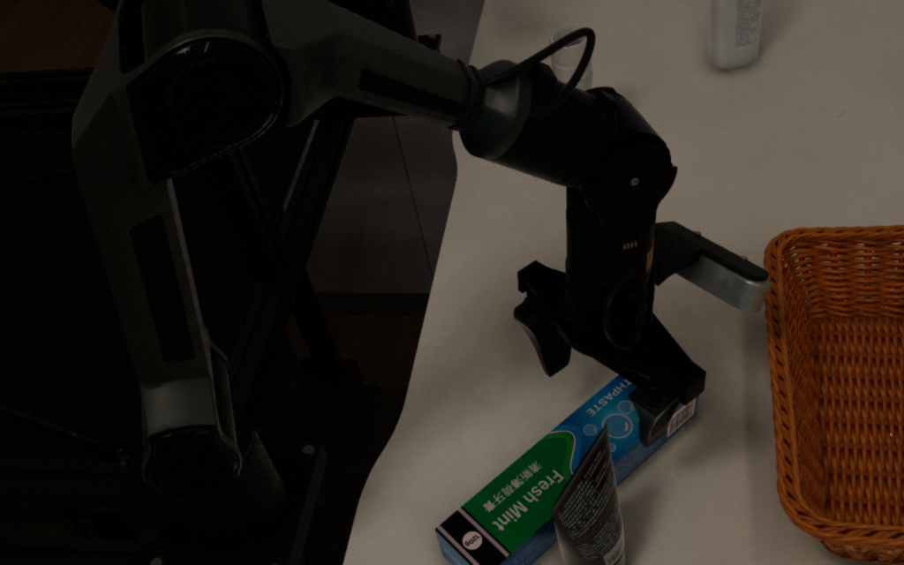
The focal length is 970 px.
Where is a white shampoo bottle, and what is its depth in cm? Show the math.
Pixel: (737, 27)
Edges: (709, 34), (758, 34)
Size in pixels = 758 - 709 = 49 px
Real size ≈ 5.6 cm
Distance = focal length · real size / size in pixels = 970 · 5.6 / 49 = 110.9 cm
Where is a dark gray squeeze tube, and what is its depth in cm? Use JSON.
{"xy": [601, 524], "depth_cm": 67.0}
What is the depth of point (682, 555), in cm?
72.6
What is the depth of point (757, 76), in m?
1.13
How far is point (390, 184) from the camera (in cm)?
173.5
